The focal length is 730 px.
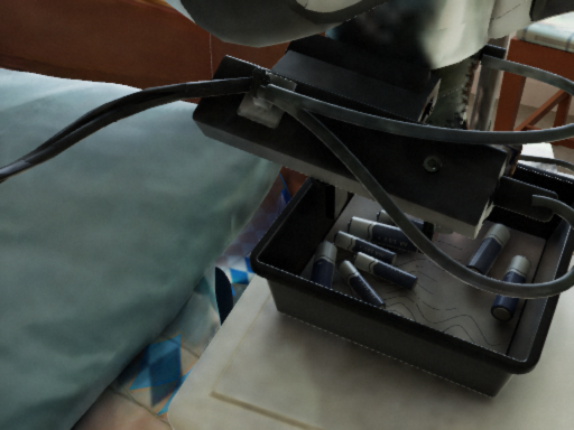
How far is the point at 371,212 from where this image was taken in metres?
0.53

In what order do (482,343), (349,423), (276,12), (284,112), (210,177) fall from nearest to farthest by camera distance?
1. (276,12)
2. (284,112)
3. (349,423)
4. (482,343)
5. (210,177)

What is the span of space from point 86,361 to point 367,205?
0.733 ft

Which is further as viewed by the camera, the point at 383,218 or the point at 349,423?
the point at 383,218

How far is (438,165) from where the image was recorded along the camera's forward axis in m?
0.28

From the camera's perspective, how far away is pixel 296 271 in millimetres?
478

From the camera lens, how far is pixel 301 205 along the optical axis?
0.47 m

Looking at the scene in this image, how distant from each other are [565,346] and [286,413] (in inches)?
7.22

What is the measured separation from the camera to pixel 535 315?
1.366 ft

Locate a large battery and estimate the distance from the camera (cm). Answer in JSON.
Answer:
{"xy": [499, 235], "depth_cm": 49.0}

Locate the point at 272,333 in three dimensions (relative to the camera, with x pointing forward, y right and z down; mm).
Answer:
(456, -9, 74)

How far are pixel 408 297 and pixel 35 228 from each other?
9.53 inches

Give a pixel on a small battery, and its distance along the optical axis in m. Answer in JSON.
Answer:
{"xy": [358, 281], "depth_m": 0.464}

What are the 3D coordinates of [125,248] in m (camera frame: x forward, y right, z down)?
(0.459, -0.102, 0.021)

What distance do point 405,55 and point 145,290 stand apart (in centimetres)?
23.2

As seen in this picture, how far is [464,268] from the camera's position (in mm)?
260

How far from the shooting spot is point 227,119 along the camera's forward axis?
0.31 meters

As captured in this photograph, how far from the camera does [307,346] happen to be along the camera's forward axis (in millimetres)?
448

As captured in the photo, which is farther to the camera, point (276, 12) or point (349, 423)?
point (349, 423)
